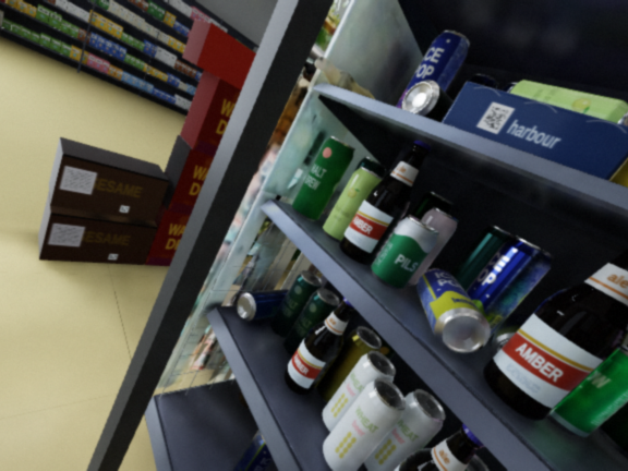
Input: Which is closer to where the photo was taken from, the surface at 478,246 or the brown beer bottle at pixel 523,376?
Output: The brown beer bottle at pixel 523,376
Input: How much farther away does the dark brown box at pixel 80,185 sit than the blue can at pixel 530,265?
Output: About 78.2 cm
Input: Nearer to camera: the white beer can at pixel 351,433, or the surface at 135,242?
Output: The white beer can at pixel 351,433
Input: distance from camera to the surface at 310,390?
Output: About 60.5 cm
Input: Which lies at a shorter distance from the camera: the surface at 601,421 or the surface at 439,92?
Output: The surface at 601,421
